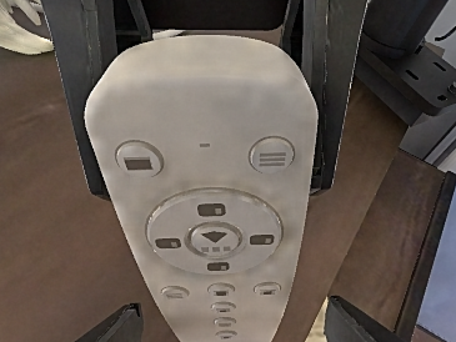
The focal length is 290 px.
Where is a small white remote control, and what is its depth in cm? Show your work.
Pixel: (191, 230)
Edges: (122, 229), (313, 163)
Size in the image = √((313 − 122)² + (229 − 163)²) = 202 px
Physical size ≈ 4.0 cm
Distance = focal length × physical size / size in the image = 290 × 4.0 / 202 = 5.7 cm
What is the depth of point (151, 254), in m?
0.068
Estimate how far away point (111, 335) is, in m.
0.074
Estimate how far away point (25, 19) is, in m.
0.323
